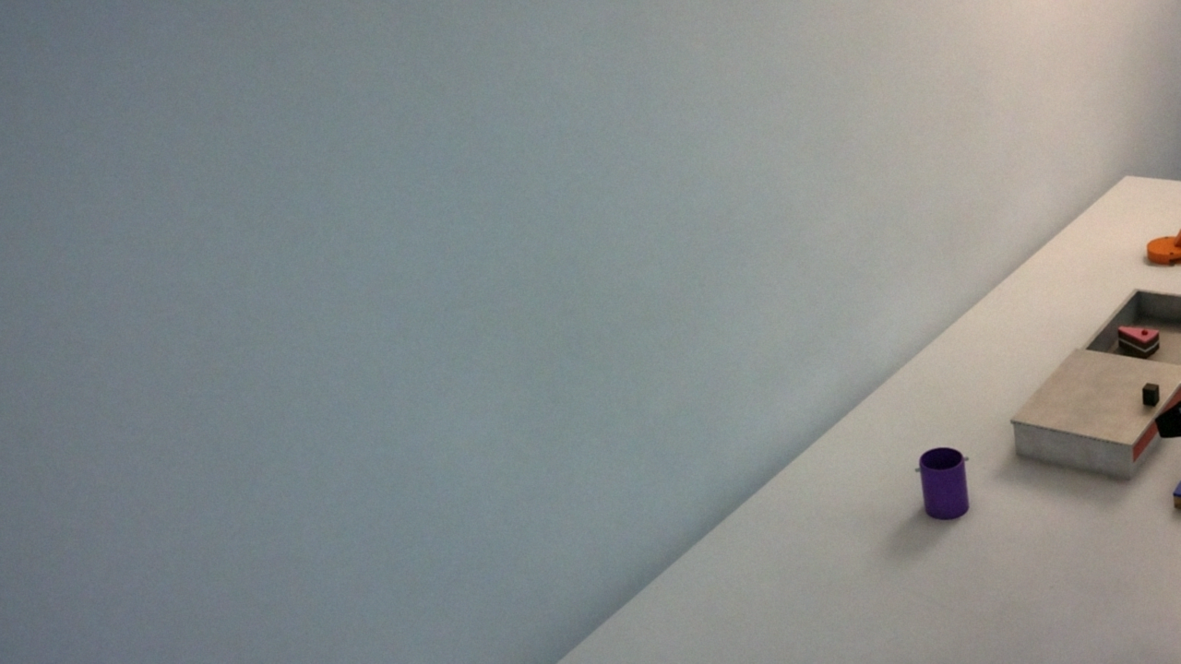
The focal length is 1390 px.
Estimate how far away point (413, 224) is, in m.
1.246
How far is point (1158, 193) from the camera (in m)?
2.196
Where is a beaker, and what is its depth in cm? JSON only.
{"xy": [940, 464], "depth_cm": 158.8}
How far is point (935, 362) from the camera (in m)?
1.877
